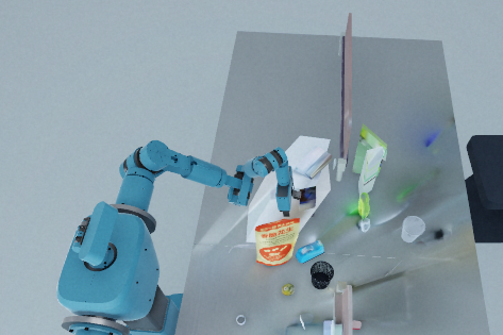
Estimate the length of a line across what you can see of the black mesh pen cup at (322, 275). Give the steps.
Real span ≈ 11.3 cm
Edge pixels: (322, 260), (322, 289)
Span in the image = 289 - 260 = 29 px
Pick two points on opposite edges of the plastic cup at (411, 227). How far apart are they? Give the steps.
Real span ≈ 11.2 cm
Edge pixels: (402, 237), (421, 218)
Span in the image = √((421 - 402)² + (237 - 218)²) = 27 px
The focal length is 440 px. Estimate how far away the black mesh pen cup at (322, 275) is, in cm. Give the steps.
Depth = focal length × real span / span in the image = 440 × 11.3 / 29 = 171.4 cm
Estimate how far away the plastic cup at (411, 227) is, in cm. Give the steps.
Depth = focal length × real span / span in the image = 440 × 11.2 / 27 = 182.5 cm
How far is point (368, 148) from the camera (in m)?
1.949
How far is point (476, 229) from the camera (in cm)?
270.5
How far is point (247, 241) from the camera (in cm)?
188.2
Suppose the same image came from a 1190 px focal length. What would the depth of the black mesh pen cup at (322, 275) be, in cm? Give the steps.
Depth = focal length × real span / span in the image = 1190 × 11.3 / 29 = 463.7 cm
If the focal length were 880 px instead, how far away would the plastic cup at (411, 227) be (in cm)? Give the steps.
Depth = focal length × real span / span in the image = 880 × 11.2 / 27 = 365.0 cm
